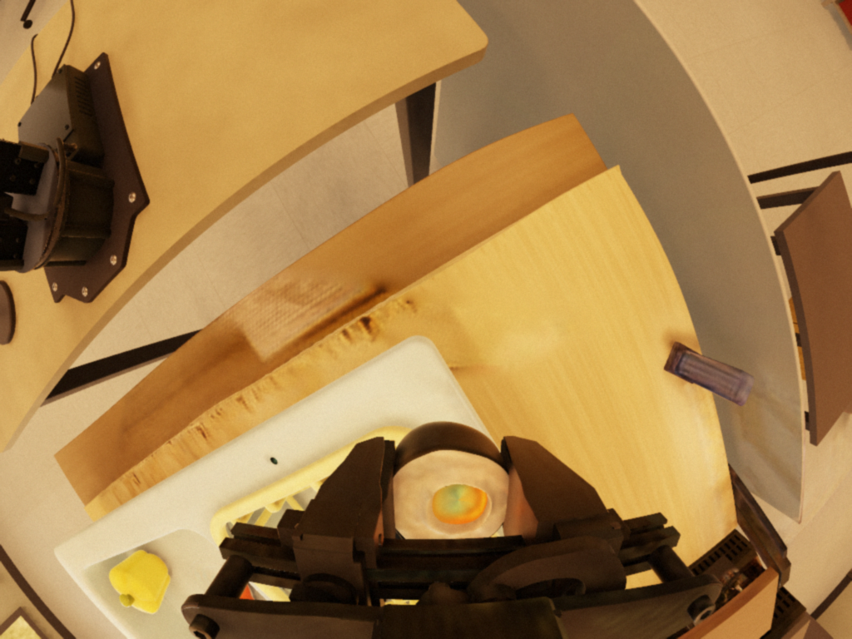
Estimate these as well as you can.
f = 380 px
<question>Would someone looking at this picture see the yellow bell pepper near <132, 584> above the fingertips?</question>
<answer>no</answer>
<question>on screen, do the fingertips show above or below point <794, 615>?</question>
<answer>above</answer>
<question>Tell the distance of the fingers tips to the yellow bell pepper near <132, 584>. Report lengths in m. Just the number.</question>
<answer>0.303</answer>
